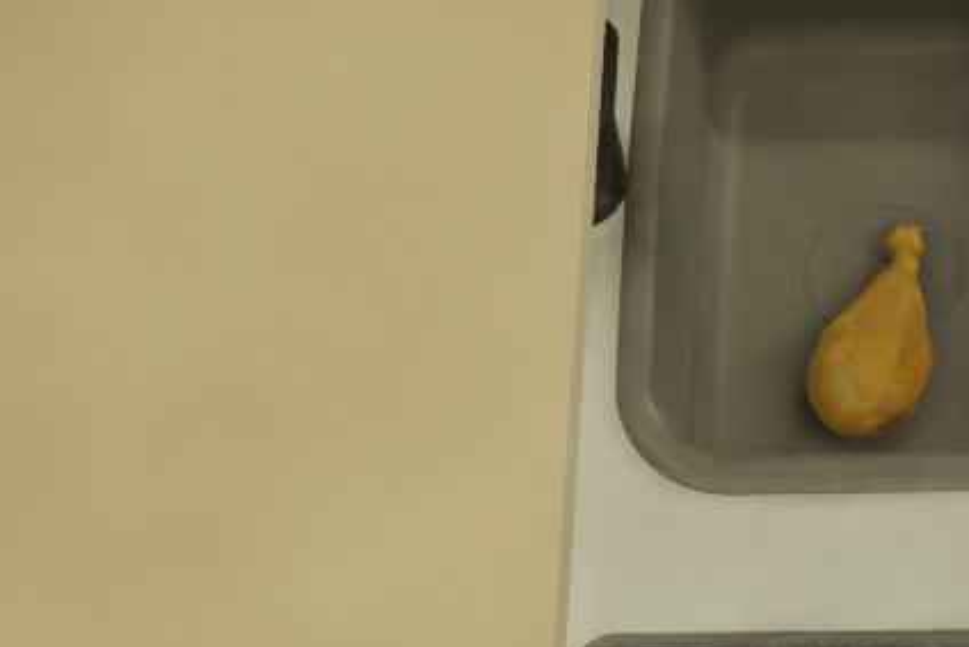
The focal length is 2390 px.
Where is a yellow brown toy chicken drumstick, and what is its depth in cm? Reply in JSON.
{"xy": [865, 378], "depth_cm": 83.9}
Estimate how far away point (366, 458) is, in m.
0.31
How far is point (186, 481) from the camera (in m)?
0.31
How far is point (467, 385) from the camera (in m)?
0.31
